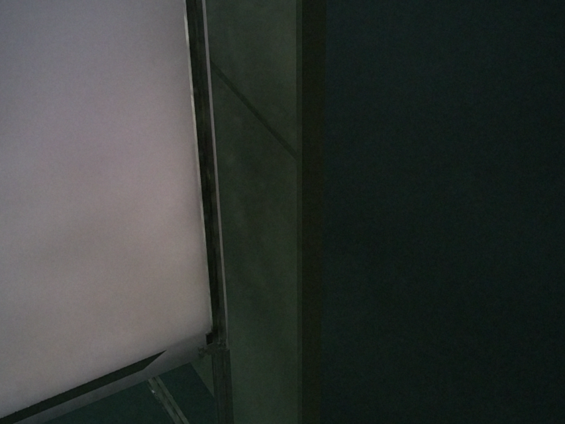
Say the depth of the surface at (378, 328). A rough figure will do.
approx. 3.5 m

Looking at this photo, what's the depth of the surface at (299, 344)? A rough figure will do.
approx. 2.5 m

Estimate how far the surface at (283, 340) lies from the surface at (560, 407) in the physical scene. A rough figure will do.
approx. 1.0 m

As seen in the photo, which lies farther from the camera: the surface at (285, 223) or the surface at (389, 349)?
the surface at (389, 349)

